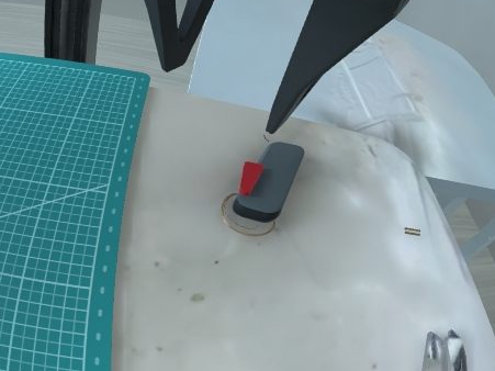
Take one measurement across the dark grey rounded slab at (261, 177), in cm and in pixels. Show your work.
Physical size ~ 2.9 cm
Endpoints: (242, 170), (290, 189)
Size in the image = sqrt((290 - 242)**2 + (189 - 170)**2) = 52 px
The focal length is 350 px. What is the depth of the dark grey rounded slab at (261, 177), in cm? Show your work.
Distance from the camera = focal length * physical size / size in the image = 350 * 2.9 / 52 = 19.5 cm
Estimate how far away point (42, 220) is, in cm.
12.7
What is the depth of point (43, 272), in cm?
11.2
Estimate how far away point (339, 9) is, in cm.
8.1
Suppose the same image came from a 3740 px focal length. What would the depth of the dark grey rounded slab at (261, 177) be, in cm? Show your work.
Distance from the camera = focal length * physical size / size in the image = 3740 * 2.9 / 52 = 208.6 cm
